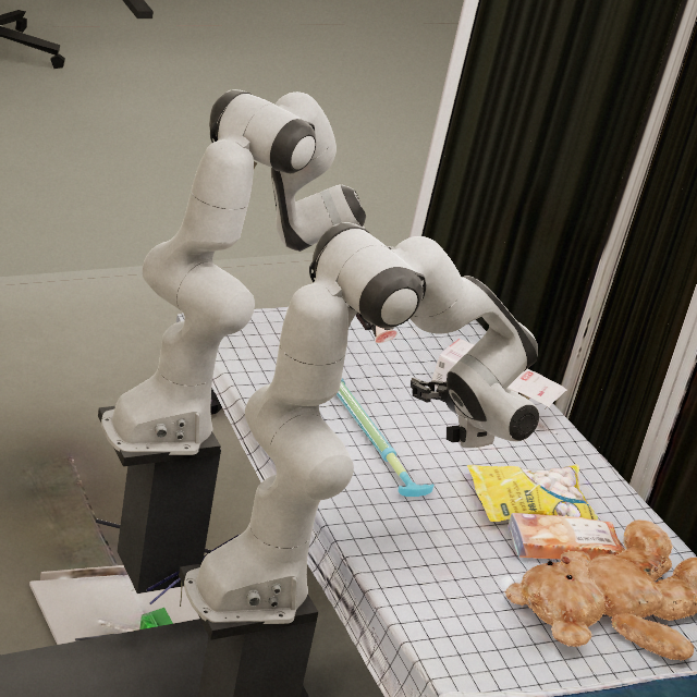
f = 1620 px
Give the depth of the brown teddy bear at pixel column 626, row 582 relative to the camera. [m] Digits only. 3.02
Give the depth of the point at column 194, row 667 relative to the camera. [m] Digits only. 3.54
Give the depth of the point at column 193, row 686 relative to the camera. [m] Digits only. 3.49
Give the depth of the point at column 175, row 696 relative to the camera. [m] Digits only. 3.45
Give the depth of the point at column 510, row 522 relative to the camera. [m] Digits only. 3.20
Give the depth of the point at column 90, row 664 relative to the camera. [m] Digits only. 3.49
In this picture, how far from the camera is the point at column 501, row 369? [m] Digits only. 2.87
